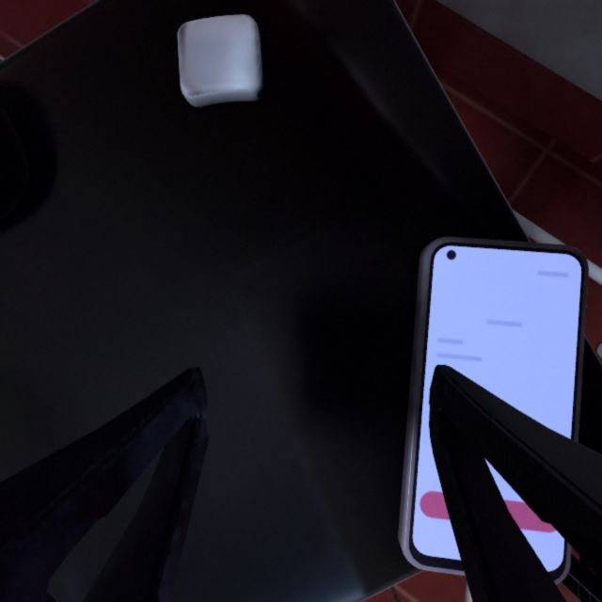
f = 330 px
Input: What's the z-distance of the point at (463, 540) from the camera in millimeters?
Output: 76mm.
Input: Which is at a greater distance from the camera, the point at (491, 423) or the point at (412, 418)?
Output: The point at (412, 418).
Input: Of the point at (498, 359) and the point at (174, 416), which sits deeper in the scene?
Output: The point at (498, 359).
